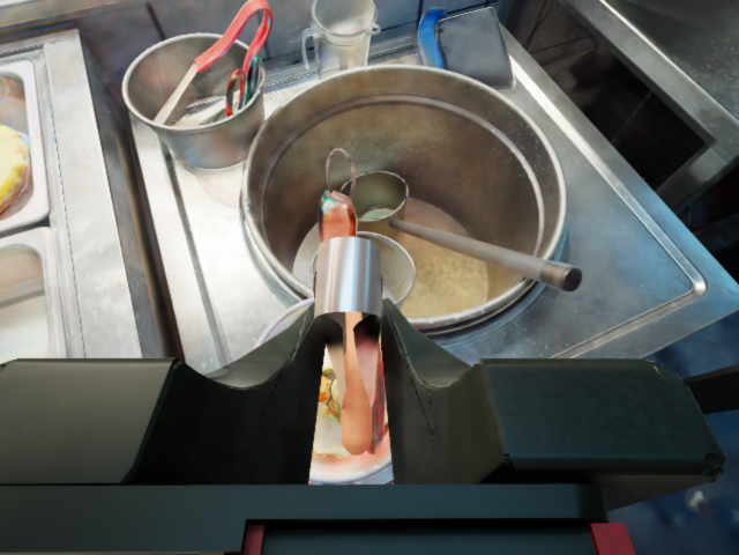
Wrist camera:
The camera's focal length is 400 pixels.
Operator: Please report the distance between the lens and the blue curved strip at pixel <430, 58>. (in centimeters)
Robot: Approximately 62.3 centimeters.
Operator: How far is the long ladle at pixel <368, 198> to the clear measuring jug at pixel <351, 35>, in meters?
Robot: ~0.343 meters
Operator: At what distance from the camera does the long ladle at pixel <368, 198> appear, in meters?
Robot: 0.837 meters or so.
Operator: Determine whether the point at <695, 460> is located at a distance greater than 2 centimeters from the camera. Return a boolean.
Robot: True
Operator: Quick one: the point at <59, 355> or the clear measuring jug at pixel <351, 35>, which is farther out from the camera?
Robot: The clear measuring jug at pixel <351, 35>, by depth.
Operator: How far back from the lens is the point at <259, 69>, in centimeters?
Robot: Approximately 50.2 centimeters.
